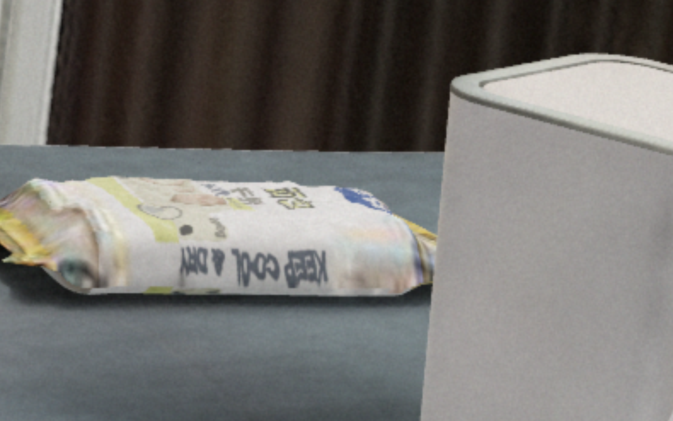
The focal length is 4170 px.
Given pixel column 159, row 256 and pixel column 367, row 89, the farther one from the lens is pixel column 367, row 89.
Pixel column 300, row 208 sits 1.94m from the camera.
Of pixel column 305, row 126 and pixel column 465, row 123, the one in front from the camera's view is pixel column 465, row 123.
